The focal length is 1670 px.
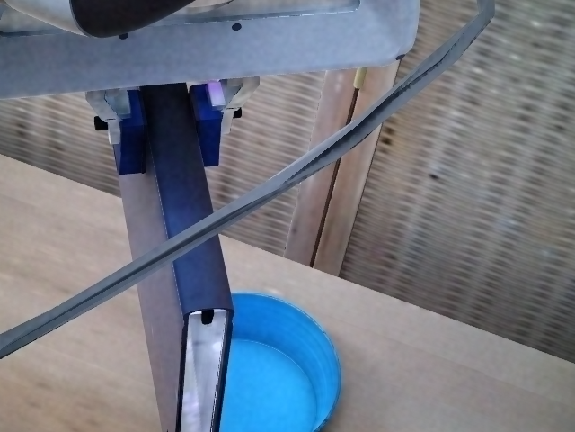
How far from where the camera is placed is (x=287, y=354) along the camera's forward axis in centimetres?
109.9

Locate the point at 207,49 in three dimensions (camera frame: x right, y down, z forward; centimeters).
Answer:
(-3.2, -6.7, 67.4)

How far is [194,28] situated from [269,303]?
0.436m

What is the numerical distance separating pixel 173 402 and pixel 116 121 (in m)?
0.125

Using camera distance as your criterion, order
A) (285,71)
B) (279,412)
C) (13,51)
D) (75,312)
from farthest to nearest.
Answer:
(279,412), (285,71), (13,51), (75,312)

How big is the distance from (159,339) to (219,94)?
11.9 centimetres

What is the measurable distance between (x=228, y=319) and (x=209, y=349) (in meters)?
0.029

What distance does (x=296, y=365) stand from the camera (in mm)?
1096

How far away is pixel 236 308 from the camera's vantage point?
1.081 meters

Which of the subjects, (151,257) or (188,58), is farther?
(188,58)

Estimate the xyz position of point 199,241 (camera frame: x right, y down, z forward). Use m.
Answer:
(-0.023, 0.007, 0.430)

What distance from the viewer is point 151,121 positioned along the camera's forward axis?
721 mm

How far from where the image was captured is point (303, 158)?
0.462 metres

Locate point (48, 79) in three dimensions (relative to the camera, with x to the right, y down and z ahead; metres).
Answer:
(-0.096, -0.055, 0.670)

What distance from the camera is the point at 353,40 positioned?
0.687 metres

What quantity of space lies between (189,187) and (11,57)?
94mm

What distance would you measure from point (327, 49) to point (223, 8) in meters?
0.052

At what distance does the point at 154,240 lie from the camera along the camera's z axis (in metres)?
0.738

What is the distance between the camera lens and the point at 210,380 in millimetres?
717

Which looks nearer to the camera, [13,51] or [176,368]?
[13,51]

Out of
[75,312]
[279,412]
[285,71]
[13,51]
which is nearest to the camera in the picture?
[75,312]

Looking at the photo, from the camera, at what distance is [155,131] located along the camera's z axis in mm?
717

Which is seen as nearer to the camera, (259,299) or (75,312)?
(75,312)
